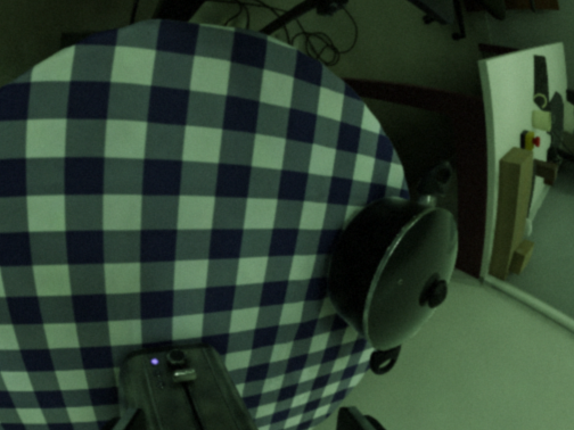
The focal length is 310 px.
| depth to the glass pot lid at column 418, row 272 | 403 millimetres |
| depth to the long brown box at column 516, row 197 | 798 millimetres |
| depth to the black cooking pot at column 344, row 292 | 435 millimetres |
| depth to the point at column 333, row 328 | 546 millimetres |
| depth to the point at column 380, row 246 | 398 millimetres |
